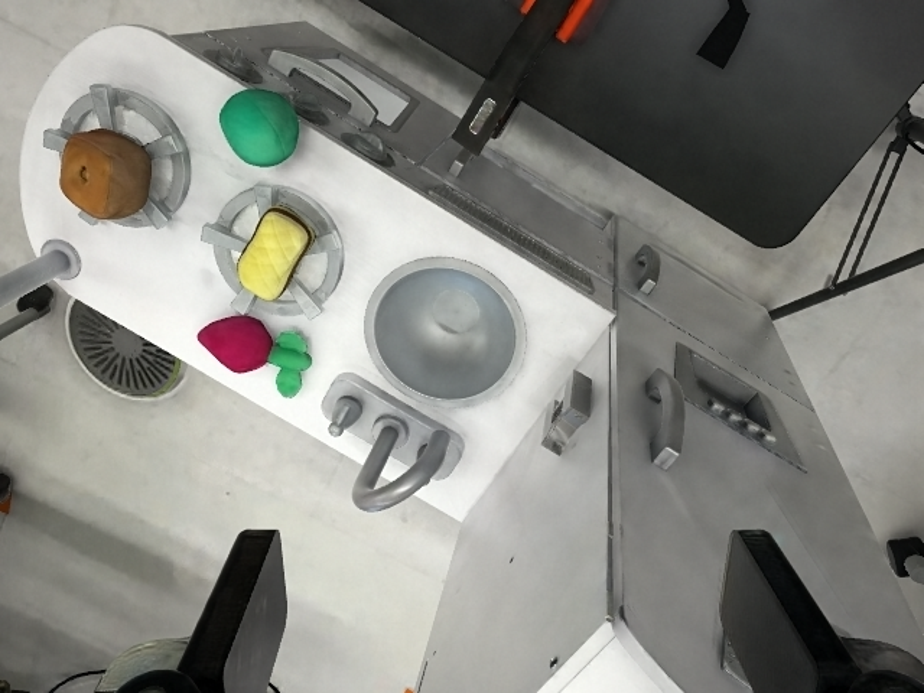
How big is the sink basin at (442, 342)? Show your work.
Actual span ~ 16.5 cm
Edge pixels: (363, 332), (526, 332)
Apparent span = 526 - 363 = 163 px
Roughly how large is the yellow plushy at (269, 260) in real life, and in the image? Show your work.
Actual span ~ 8.5 cm
Edge pixels: (251, 291), (297, 213)
Apparent span = sqrt((297 - 251)**2 + (291 - 213)**2) = 91 px
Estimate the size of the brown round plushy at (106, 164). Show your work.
Actual span ~ 8.1 cm
Edge pixels: (101, 219), (110, 130)
Apparent span = sqrt((110 - 101)**2 + (219 - 130)**2) = 89 px
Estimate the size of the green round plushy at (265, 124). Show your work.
Actual span ~ 6.4 cm
Edge pixels: (228, 143), (294, 110)
Apparent span = sqrt((294 - 228)**2 + (143 - 110)**2) = 74 px
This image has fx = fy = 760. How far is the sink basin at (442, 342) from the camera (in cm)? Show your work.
Depth = focal length * actual span / apparent span = 760 * 16.5 / 163 = 76.9 cm
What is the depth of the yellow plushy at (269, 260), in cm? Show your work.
Depth = focal length * actual span / apparent span = 760 * 8.5 / 91 = 71.0 cm
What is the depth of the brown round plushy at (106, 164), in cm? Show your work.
Depth = focal length * actual span / apparent span = 760 * 8.1 / 89 = 69.2 cm
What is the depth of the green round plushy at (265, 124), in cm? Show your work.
Depth = focal length * actual span / apparent span = 760 * 6.4 / 74 = 65.7 cm
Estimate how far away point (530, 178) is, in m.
1.059
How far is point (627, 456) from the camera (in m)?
0.518
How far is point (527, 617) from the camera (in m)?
0.495
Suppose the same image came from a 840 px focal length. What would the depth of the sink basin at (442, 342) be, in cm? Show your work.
Depth = focal length * actual span / apparent span = 840 * 16.5 / 163 = 85.0 cm
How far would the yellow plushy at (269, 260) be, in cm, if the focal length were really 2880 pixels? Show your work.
Depth = focal length * actual span / apparent span = 2880 * 8.5 / 91 = 269.0 cm
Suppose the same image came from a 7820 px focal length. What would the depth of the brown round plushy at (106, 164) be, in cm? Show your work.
Depth = focal length * actual span / apparent span = 7820 * 8.1 / 89 = 711.7 cm
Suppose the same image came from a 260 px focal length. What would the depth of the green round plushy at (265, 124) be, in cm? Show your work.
Depth = focal length * actual span / apparent span = 260 * 6.4 / 74 = 22.5 cm
